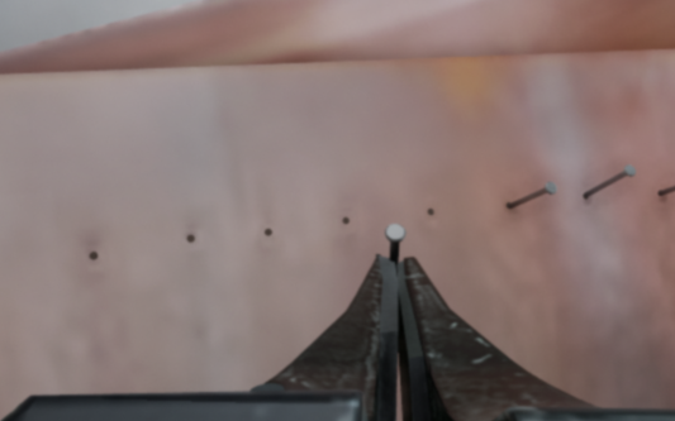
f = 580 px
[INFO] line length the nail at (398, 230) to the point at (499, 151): 0.118 metres.
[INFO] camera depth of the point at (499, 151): 0.232 metres.
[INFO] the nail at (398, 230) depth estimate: 0.129 metres.
